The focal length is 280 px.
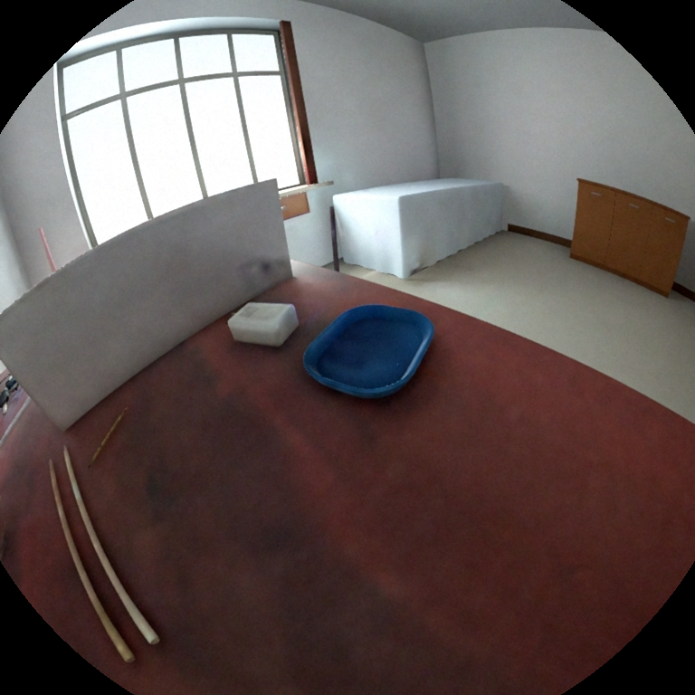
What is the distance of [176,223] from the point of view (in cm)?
21.8

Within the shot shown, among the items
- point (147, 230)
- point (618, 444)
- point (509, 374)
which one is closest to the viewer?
point (618, 444)

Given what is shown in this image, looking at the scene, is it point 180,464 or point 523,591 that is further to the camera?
point 180,464

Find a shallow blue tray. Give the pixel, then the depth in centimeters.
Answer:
[377, 347], 21.1 centimeters

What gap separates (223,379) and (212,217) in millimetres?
169

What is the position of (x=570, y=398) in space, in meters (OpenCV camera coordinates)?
(0.148, 0.034, 0.143)

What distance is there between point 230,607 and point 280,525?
0.051 meters

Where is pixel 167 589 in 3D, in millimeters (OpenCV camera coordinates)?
(-90, 121, 82)

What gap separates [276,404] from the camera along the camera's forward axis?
0.181 m

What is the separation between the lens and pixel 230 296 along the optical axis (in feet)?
0.985

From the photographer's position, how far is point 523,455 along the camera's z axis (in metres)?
0.123

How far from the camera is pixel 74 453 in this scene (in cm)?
15.2

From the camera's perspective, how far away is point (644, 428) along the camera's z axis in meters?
0.105

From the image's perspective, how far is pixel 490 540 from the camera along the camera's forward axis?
0.093m

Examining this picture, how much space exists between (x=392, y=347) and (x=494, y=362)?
77 mm

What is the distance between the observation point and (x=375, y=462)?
0.454ft

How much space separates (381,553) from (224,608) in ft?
0.256

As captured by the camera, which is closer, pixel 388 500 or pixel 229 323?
pixel 388 500

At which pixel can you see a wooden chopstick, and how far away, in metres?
(89, 529), 0.096 metres
